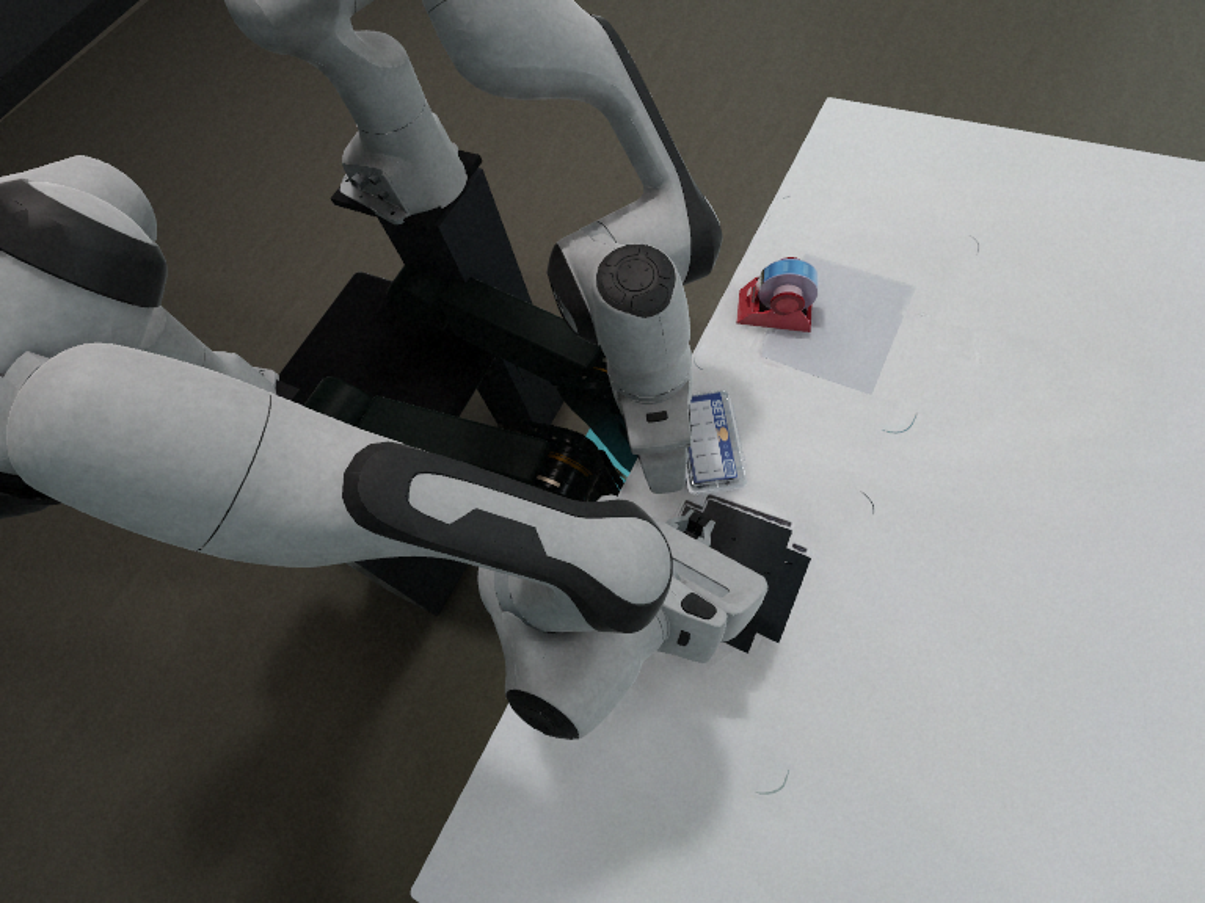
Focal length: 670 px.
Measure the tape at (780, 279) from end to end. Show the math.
Real size ≈ 10.4 cm
Edge pixels: (742, 288), (817, 296)
Apparent size = √((817 - 742)² + (296 - 288)²) = 75 px
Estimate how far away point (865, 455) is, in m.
0.791
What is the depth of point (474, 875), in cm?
65.2
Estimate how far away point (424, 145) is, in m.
1.011
